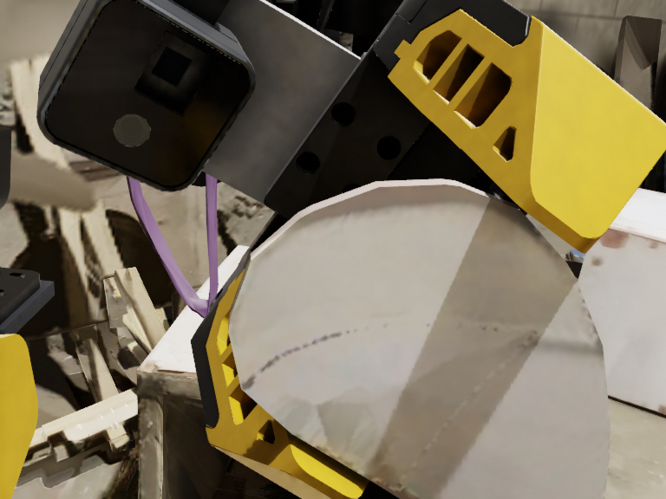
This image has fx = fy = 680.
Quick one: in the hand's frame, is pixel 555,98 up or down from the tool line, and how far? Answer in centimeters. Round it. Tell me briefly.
The gripper should go 3cm up.
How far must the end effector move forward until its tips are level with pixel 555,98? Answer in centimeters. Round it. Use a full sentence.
The fingertips would draw level with pixel 555,98 after a forward move of 3cm.
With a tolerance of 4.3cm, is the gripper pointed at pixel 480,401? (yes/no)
yes
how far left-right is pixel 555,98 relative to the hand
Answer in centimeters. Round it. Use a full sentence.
Measured sideways from the fingers, the position of pixel 555,98 is 3cm to the right.
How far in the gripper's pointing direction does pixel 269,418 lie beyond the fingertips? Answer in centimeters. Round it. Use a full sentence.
Only counting the approach direction, pixel 269,418 is forward of the fingertip plane by 3cm.
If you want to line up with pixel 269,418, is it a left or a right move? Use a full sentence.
From the hand's current position, pixel 269,418 is to the left.
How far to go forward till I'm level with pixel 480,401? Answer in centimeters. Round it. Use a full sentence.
The forward distance from the fingertips along the tool axis to pixel 480,401 is 2cm.
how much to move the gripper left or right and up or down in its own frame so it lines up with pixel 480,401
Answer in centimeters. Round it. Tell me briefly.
Go 2cm to the right and 2cm down.
